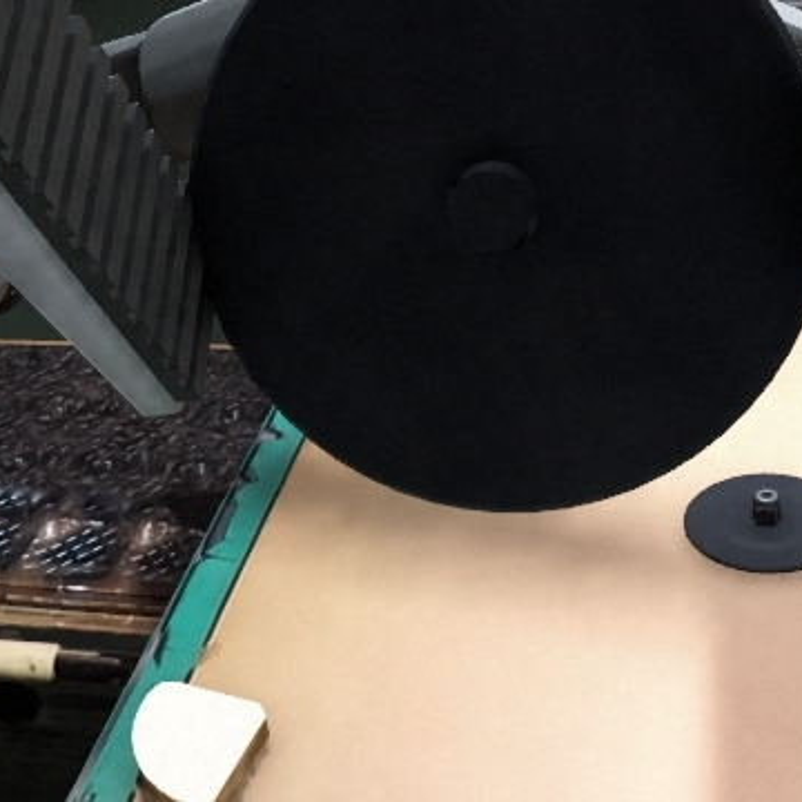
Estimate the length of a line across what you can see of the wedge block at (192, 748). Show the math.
True size ≈ 4.5 cm
Edges: (131, 732), (252, 764)
Apparent size = √((252 - 131)² + (764 - 732)²) = 125 px
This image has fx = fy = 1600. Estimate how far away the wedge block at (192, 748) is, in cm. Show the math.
Distance from the camera = focal length · true size / apparent size = 1600 · 4.5 / 125 = 57.6 cm
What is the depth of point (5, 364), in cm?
138.0
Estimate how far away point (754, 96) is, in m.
0.149
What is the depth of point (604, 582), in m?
0.614
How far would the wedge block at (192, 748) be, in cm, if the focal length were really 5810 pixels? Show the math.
Distance from the camera = focal length · true size / apparent size = 5810 · 4.5 / 125 = 209.2 cm
